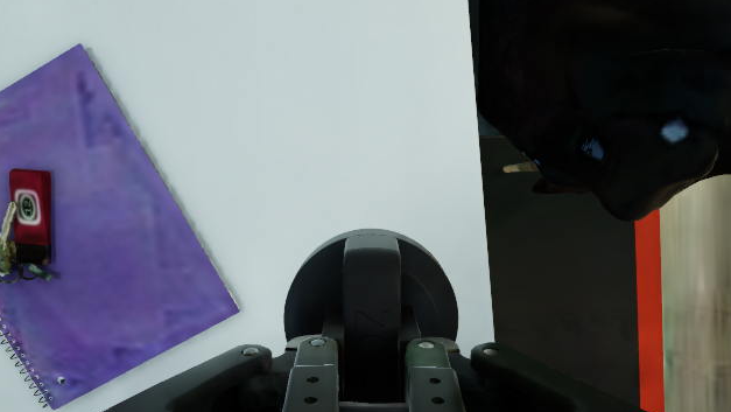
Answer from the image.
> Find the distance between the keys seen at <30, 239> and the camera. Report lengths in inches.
about 16.4 inches
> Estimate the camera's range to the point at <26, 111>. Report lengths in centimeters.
about 41.1 centimeters
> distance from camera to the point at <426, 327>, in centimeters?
about 19.4 centimeters
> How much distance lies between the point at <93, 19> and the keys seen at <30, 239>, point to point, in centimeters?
about 19.8 centimeters
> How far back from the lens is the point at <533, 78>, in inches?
about 19.5 inches
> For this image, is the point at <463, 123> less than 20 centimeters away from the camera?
no
